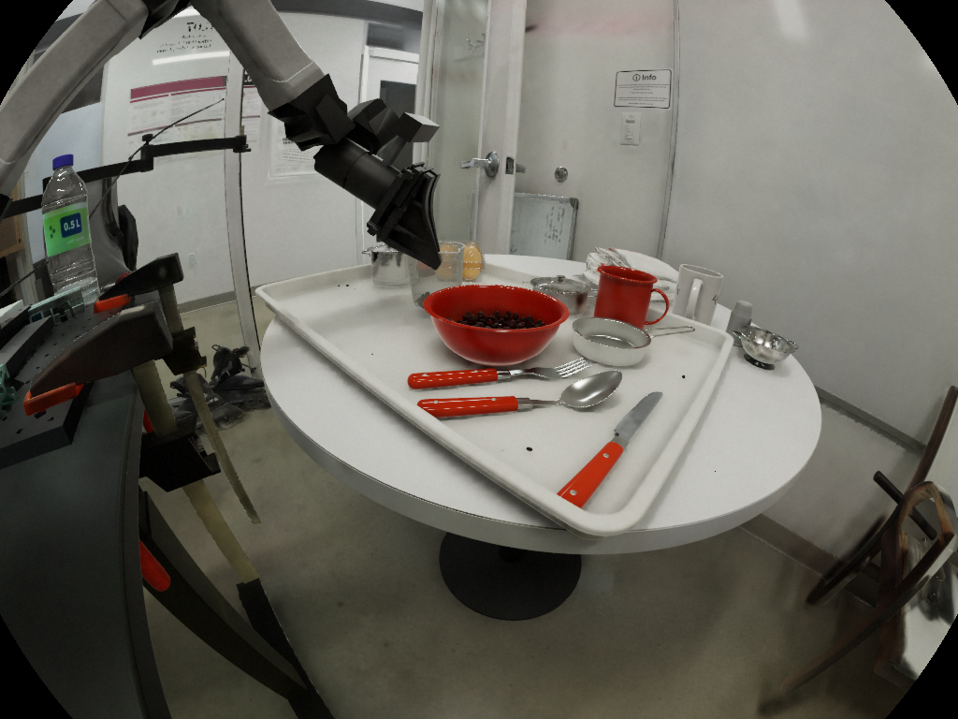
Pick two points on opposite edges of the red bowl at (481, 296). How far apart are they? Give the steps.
True size ≈ 12.8 cm
Edges: (434, 325), (560, 325)
Size in the image = 560 − 434 = 126 px
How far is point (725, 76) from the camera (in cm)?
67.8
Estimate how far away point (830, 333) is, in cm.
67.7
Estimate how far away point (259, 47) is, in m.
0.233
